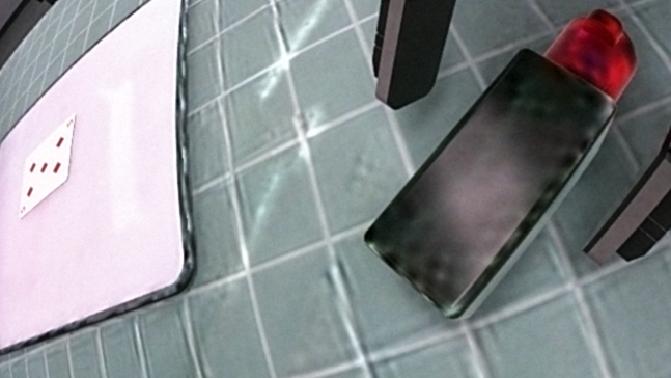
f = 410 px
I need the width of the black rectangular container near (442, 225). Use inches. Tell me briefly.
Around 1.5 inches, I'd say.
